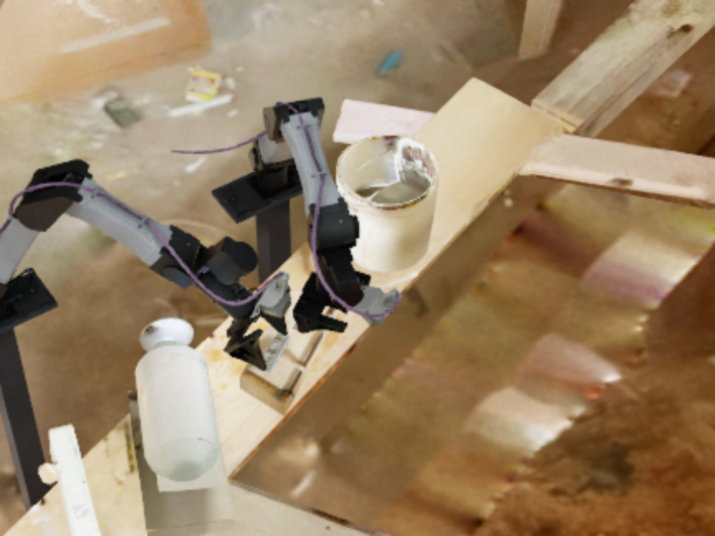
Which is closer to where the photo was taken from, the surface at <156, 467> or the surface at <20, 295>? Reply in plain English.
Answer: Comparing the surface at <156, 467> with the surface at <20, 295>, the nearer to the camera is the surface at <156, 467>.
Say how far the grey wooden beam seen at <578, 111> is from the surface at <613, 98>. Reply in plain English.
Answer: In the real scene, the grey wooden beam seen at <578, 111> and the surface at <613, 98> are separated by 0.09 metres, point to point.
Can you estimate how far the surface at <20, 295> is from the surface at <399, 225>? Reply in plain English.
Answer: The surface at <20, 295> lies at a distance from the surface at <399, 225> of about 0.72 metres.
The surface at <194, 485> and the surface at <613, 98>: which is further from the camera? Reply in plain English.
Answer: In this photo, of the surface at <194, 485> and the surface at <613, 98>, the more distant one is the surface at <613, 98>.
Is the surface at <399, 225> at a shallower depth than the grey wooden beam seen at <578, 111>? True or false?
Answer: True.
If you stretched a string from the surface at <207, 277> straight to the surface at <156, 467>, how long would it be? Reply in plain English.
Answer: As the crow flies, the surface at <207, 277> to the surface at <156, 467> is 0.37 metres.
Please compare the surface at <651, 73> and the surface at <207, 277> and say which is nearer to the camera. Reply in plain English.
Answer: The nearer to the camera, of the surface at <651, 73> and the surface at <207, 277>, is the surface at <207, 277>.
